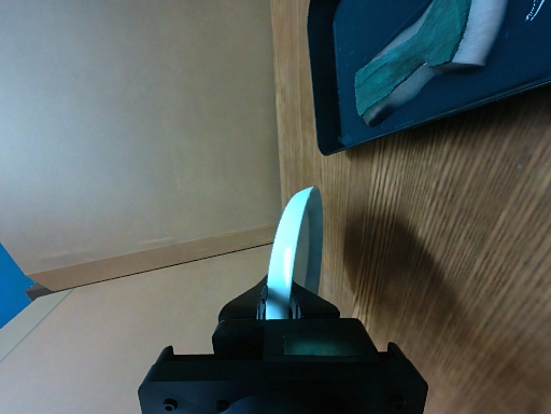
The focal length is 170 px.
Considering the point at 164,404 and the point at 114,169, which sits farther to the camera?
the point at 114,169

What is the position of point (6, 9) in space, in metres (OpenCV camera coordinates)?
(-0.496, -0.365, 0.314)

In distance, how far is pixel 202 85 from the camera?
17.16 inches

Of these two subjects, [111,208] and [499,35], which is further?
[111,208]

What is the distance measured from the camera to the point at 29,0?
1.045ft

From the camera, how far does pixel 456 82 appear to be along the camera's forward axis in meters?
0.117

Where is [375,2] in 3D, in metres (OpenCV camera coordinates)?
(0.094, -0.193, 0.161)

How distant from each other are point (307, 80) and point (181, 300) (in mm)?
597

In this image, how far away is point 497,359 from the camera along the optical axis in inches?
5.14

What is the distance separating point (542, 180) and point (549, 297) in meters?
0.071

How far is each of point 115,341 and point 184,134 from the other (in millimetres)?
507

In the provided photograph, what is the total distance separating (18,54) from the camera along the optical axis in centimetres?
33.5

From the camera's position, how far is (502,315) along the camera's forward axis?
0.408ft

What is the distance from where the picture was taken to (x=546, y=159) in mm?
97

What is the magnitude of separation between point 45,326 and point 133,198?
0.360 metres

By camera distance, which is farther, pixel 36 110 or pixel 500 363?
pixel 36 110

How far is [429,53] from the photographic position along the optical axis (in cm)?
11.8
